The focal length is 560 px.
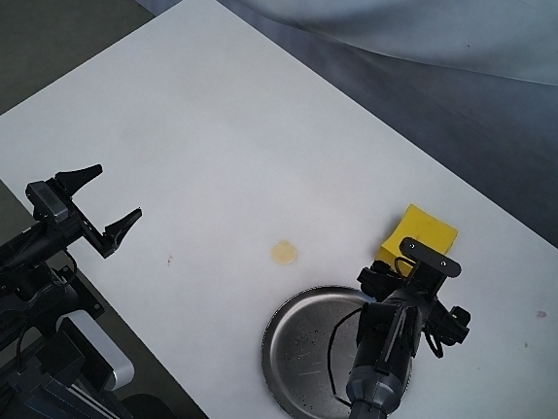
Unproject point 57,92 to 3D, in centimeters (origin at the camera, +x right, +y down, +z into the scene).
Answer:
(-52.2, -27.5, 131.9)

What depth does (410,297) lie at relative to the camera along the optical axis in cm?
70.4

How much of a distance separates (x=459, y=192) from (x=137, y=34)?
2.846 feet

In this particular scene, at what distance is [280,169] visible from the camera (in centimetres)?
120.9

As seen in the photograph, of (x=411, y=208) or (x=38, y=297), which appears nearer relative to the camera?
(x=38, y=297)

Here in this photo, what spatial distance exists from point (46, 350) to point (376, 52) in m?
1.233

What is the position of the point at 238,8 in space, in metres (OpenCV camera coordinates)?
(-0.140, -0.691, 1.950)

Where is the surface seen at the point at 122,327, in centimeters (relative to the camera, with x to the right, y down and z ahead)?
(-50.7, 38.2, 180.3)

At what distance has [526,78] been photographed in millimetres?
1248

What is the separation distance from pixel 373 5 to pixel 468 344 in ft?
2.729

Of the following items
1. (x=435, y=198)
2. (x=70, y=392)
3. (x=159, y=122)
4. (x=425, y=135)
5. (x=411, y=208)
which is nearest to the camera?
(x=70, y=392)

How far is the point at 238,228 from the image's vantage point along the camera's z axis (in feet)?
3.725

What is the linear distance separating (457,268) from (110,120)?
0.872m

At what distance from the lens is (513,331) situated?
1.030m

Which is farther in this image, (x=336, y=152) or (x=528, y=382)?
(x=336, y=152)

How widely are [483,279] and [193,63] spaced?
82.0 centimetres

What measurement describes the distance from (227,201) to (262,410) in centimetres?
42.6

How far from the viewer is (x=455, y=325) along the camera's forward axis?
76.5cm

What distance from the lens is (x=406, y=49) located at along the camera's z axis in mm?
1421

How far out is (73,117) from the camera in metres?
1.282

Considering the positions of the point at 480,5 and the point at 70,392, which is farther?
the point at 480,5

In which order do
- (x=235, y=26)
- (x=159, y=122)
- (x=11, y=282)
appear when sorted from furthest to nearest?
(x=235, y=26)
(x=159, y=122)
(x=11, y=282)

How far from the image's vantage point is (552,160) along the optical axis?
1.360 m
